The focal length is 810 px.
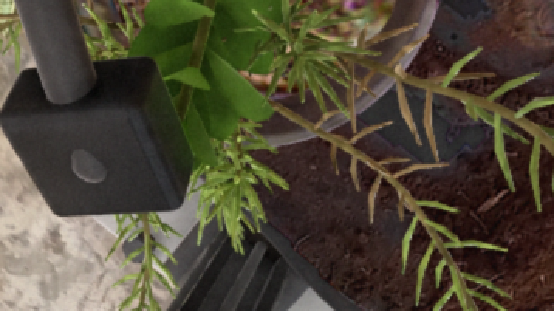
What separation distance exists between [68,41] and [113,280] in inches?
48.14

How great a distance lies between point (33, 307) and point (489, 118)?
1319 mm

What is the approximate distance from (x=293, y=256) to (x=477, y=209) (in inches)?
4.46

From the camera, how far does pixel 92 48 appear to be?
0.305m

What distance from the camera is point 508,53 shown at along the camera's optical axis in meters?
0.433

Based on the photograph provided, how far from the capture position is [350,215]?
18.84 inches

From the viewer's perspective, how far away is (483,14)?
431 millimetres

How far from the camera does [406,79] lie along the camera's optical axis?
0.248 meters

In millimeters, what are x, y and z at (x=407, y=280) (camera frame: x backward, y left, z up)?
(-480, -76, -73)

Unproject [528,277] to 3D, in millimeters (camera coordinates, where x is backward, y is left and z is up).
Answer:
(-461, -140, -68)

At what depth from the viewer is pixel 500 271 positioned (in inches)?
18.21

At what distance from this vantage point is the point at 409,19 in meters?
0.350

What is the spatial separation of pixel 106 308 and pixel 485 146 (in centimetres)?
106.5

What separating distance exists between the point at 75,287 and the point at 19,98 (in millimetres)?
1242

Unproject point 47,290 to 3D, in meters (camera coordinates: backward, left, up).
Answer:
(-1.408, 0.406, -0.238)

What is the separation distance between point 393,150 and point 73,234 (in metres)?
0.999

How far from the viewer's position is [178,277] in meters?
1.027

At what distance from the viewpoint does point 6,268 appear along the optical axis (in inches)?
55.58
